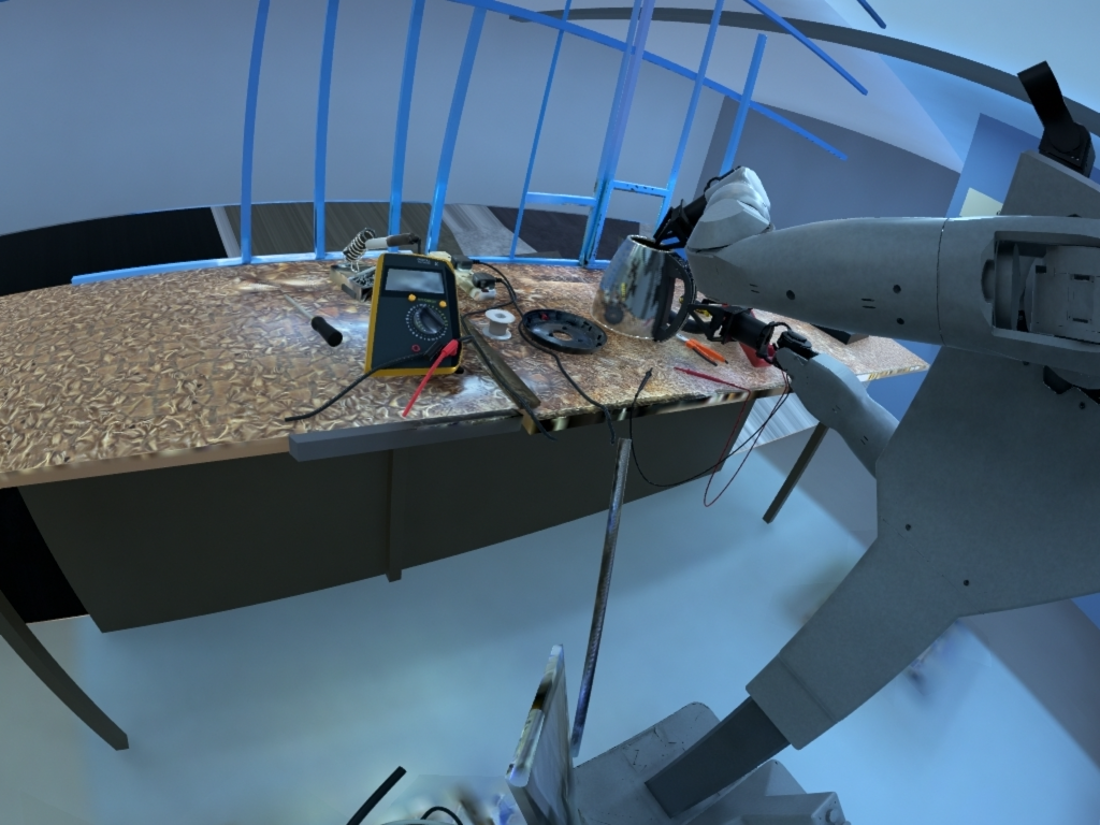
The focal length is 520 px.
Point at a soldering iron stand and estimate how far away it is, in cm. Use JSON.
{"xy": [351, 277], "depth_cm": 95.2}
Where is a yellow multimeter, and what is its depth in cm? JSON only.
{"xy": [416, 291], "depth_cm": 73.9}
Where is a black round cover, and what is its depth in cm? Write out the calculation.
Location: (543, 320)
Edges: (522, 318), (603, 345)
Size in the image = sqrt((603 - 522)^2 + (345 - 318)^2) = 85 px
Actual size ≈ 16.5 cm
Depth = focal length * actual size / size in the image = 520 * 16.5 / 85 = 100.9 cm
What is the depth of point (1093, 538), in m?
0.312
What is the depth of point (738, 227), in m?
0.541
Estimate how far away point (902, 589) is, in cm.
51.9
